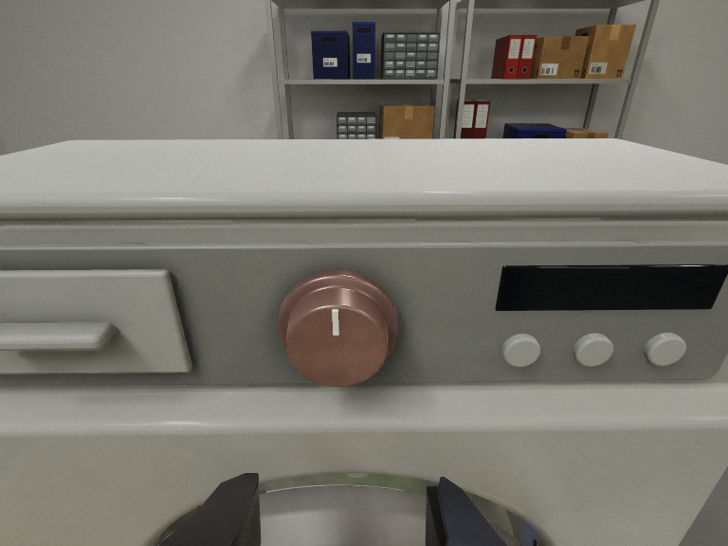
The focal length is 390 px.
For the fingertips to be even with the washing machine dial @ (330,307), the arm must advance 0.019 m.
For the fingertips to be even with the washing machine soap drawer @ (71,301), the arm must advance 0.033 m.
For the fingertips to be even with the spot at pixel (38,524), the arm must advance 0.060 m.
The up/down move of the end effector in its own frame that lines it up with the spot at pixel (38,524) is 0.066 m down.
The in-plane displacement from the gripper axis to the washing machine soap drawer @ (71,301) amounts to 0.108 m left and 0.057 m up.
